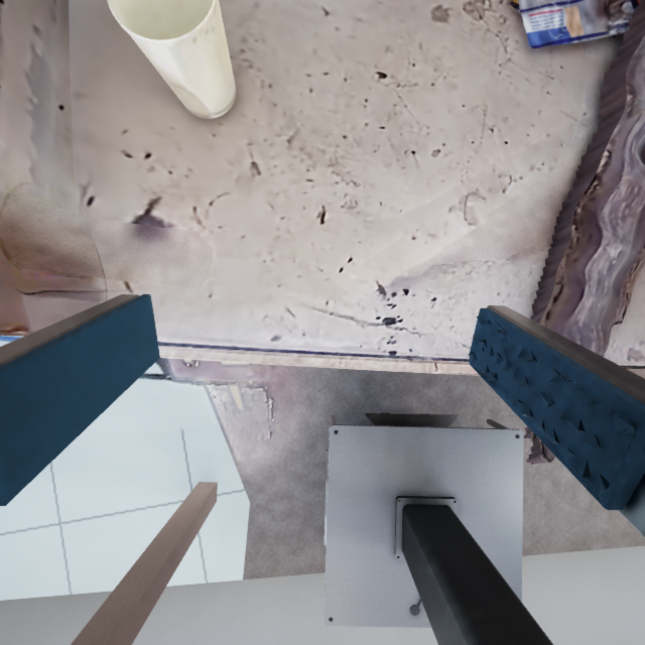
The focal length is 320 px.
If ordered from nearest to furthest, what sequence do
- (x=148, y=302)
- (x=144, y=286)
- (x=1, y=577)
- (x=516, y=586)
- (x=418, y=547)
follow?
(x=148, y=302) < (x=144, y=286) < (x=418, y=547) < (x=516, y=586) < (x=1, y=577)

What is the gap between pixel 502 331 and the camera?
0.08 m

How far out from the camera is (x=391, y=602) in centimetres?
93.1

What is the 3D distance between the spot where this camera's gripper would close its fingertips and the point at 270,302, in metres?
0.26

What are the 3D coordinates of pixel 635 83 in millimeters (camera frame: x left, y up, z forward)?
(-317, 242, 328)

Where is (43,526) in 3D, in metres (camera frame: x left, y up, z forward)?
(1.033, -0.757, 1.202)

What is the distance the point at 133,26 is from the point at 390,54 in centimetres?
25.6

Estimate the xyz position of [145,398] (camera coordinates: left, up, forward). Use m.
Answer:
(0.666, -0.286, 1.219)

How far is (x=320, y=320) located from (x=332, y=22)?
33.4 centimetres

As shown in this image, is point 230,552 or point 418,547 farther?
point 230,552

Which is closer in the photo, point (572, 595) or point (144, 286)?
point (144, 286)

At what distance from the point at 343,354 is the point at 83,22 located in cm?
46.6

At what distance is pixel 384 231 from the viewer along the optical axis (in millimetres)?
357

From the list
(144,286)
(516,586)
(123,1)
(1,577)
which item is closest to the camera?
(123,1)

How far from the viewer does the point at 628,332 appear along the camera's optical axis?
36.0 centimetres

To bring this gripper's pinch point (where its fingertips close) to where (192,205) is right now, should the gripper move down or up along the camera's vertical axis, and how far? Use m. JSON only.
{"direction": "up", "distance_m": 0.131}

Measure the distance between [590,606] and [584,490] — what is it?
0.43 m

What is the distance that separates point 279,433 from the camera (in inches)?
48.18

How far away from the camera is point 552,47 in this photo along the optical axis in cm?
36.5

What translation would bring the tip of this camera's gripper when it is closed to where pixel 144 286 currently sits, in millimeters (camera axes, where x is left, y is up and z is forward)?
(191, 42, 255)

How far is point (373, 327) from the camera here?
0.35m

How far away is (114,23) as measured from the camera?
0.36 metres

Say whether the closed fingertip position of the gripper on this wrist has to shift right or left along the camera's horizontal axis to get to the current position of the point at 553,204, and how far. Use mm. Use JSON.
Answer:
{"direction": "right", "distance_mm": 260}

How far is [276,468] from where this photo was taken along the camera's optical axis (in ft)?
4.00

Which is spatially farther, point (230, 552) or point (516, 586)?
point (230, 552)

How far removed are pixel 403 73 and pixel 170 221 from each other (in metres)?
0.31

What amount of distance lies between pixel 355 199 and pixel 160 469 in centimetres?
127.1
